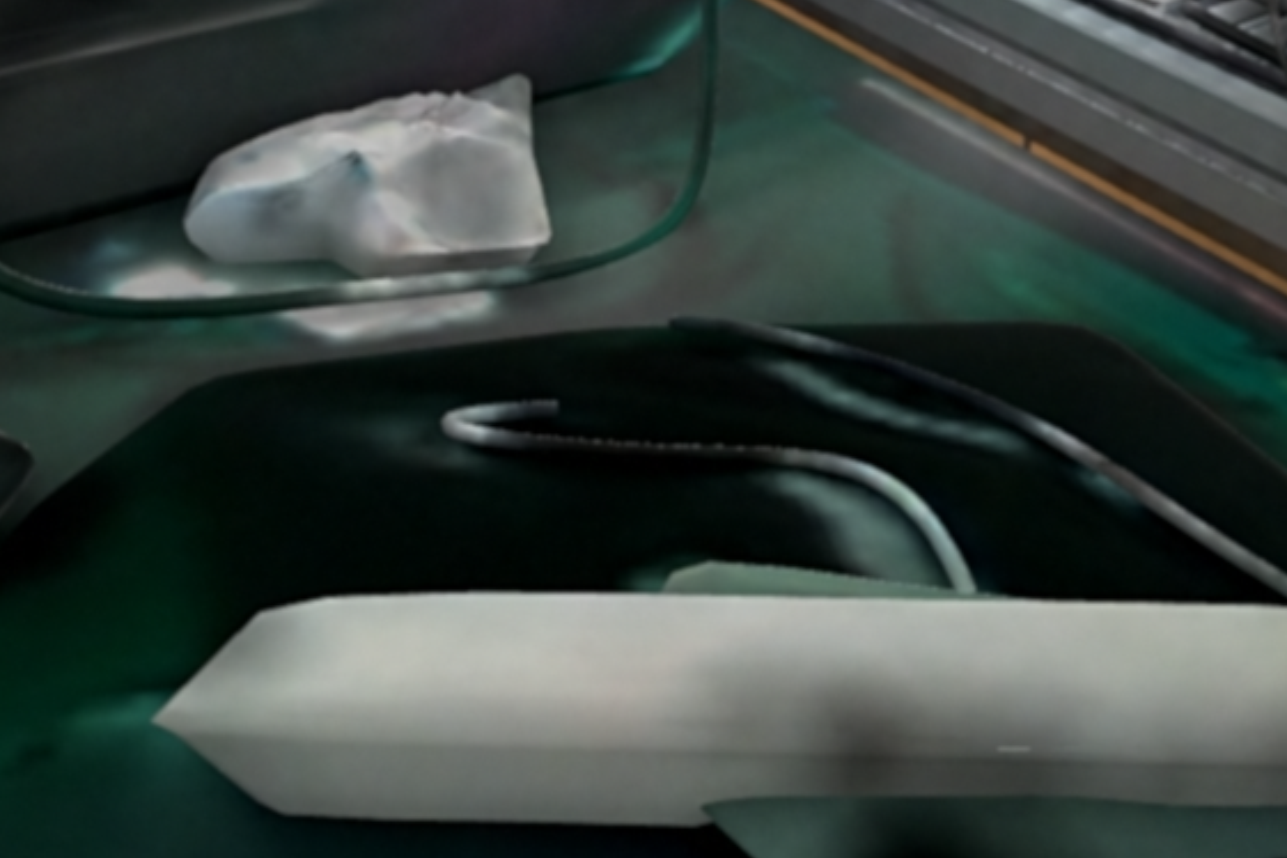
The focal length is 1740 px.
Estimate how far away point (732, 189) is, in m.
0.546
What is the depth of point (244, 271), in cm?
48.1
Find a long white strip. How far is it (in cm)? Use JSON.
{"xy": [659, 671], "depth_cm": 31.6}
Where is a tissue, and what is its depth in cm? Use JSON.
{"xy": [450, 191], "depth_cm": 49.6}
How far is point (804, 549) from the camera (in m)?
0.389
